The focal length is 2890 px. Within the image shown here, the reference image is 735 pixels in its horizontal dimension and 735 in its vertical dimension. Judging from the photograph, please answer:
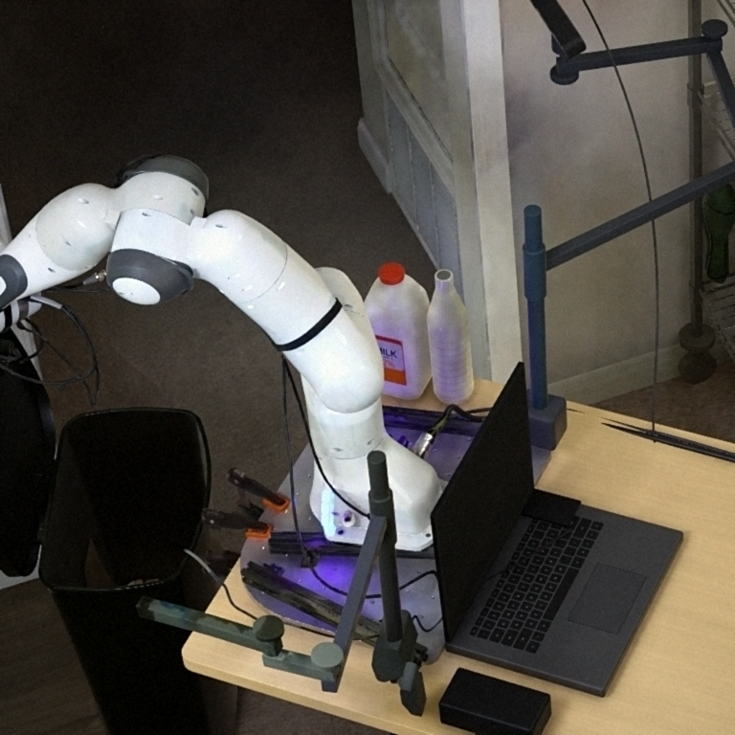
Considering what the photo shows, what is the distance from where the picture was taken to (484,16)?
16.079 feet

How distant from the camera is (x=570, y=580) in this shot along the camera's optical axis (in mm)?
4279

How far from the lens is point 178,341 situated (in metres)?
5.837

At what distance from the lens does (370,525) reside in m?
3.906

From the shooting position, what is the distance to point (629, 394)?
5618mm

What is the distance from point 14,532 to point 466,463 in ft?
2.979

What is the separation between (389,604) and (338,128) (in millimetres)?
2399

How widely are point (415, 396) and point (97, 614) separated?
623 millimetres

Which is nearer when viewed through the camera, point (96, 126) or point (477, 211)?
point (477, 211)

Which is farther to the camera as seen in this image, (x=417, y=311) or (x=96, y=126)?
(x=96, y=126)

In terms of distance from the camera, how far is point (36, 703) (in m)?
5.185

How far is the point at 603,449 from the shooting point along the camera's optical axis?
176.97 inches

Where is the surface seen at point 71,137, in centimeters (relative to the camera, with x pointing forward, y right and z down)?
(634.2, -65.0, -50.5)

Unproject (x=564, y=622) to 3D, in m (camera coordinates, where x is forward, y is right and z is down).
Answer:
(4.221, 0.287, 0.373)

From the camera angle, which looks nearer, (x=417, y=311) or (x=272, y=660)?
(x=272, y=660)

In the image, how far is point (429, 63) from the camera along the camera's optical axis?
551.0 cm

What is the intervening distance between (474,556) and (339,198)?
6.595 ft
